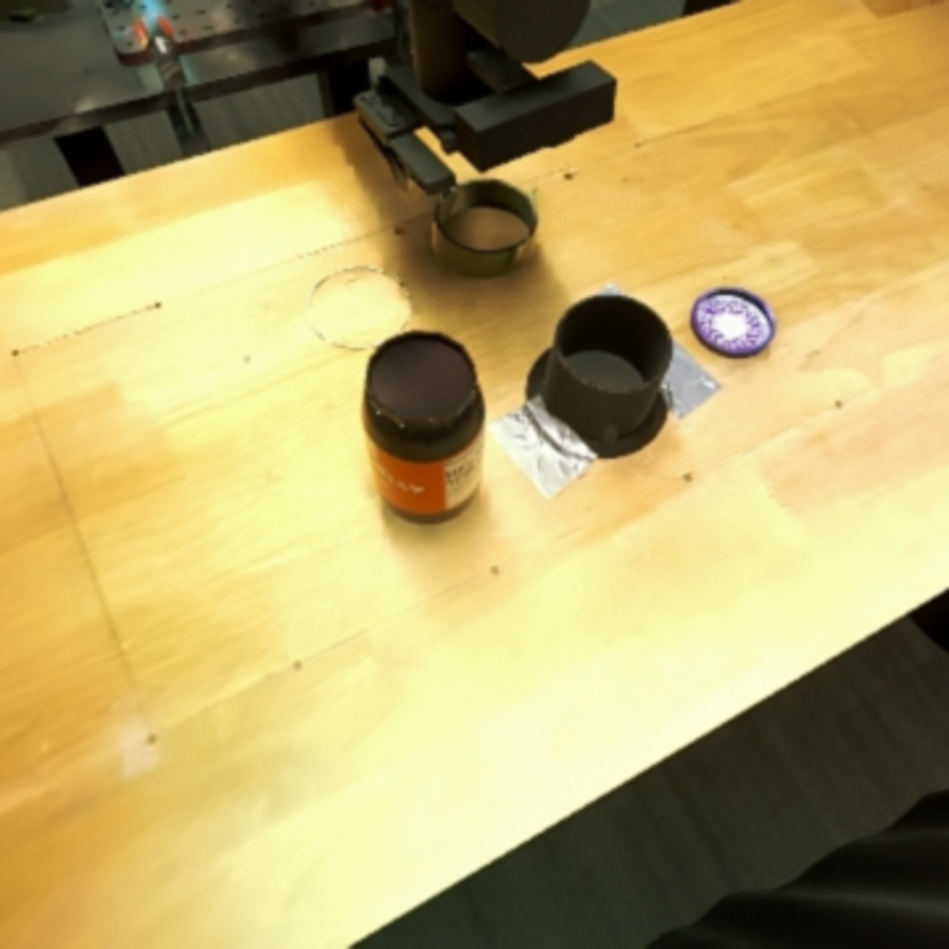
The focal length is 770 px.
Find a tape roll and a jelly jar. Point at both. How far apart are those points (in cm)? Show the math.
Tape roll: pixel (499, 262), depth ~ 60.3 cm
Jelly jar: pixel (423, 412), depth ~ 41.1 cm
Difference in the image plane ~ 13.8 cm
Depth difference = 60.3 - 41.1 = 19.2 cm
Distance = sqrt(difference in the image plane**2 + depth difference**2) = sqrt(13.8**2 + 19.2**2) = 23.6 cm
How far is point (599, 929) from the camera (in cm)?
116.1
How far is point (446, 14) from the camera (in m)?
0.43
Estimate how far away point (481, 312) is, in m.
0.60
